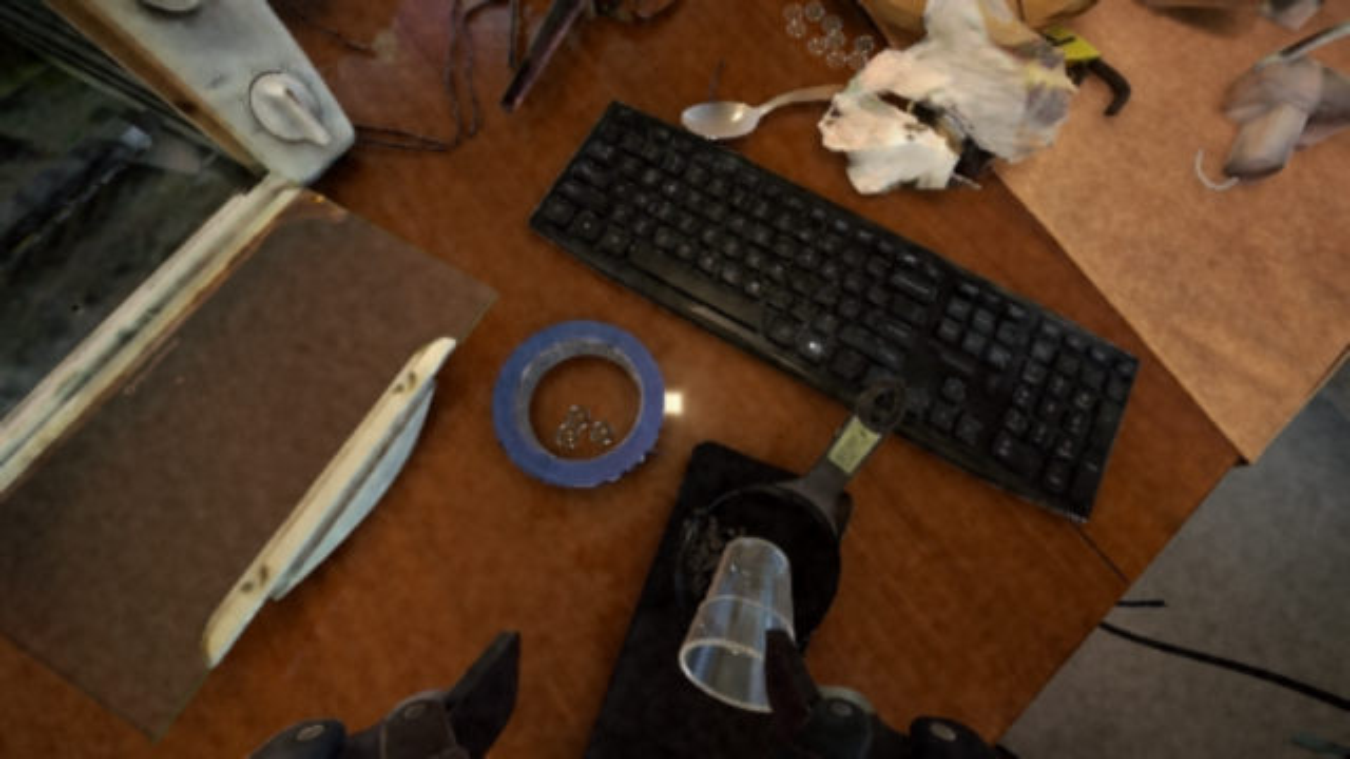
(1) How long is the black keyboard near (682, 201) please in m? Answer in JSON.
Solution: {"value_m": 0.436}
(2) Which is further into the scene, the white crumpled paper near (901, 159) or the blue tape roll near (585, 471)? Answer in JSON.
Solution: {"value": "white crumpled paper"}
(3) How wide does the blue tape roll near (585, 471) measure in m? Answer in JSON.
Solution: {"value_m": 0.107}
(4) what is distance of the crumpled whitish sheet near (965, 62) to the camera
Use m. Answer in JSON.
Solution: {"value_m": 0.351}
